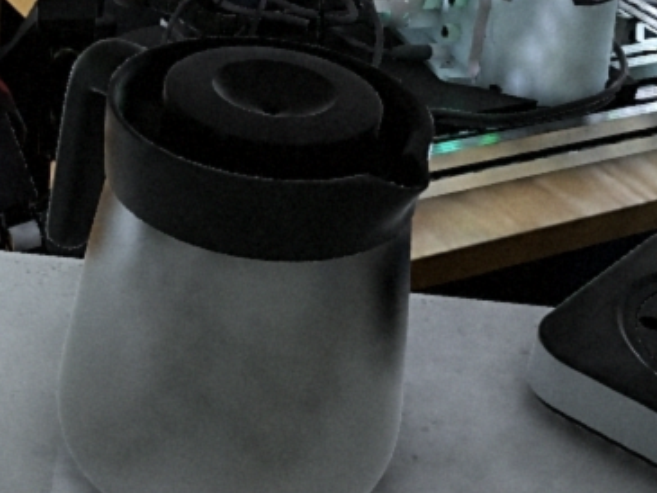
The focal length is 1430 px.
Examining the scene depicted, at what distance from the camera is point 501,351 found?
0.77 metres

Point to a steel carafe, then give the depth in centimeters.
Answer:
(240, 290), 54.6 centimeters

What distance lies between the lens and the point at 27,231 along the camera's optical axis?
822 mm

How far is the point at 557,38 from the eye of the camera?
1178 millimetres

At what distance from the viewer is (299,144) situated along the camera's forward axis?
53.9 centimetres

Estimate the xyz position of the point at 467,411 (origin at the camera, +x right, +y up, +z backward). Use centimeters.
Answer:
(6.8, -8.2, -71.7)

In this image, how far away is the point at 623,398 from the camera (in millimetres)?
686

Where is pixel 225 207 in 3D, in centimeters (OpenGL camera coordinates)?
(-3.8, 1.4, -52.7)

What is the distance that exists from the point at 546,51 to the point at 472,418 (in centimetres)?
53.9

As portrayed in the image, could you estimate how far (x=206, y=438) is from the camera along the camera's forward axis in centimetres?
57.2

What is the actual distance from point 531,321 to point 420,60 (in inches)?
18.54

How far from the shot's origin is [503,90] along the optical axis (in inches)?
47.12

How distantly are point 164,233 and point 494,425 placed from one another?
0.24 meters

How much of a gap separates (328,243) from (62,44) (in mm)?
419

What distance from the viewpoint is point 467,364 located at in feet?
2.46
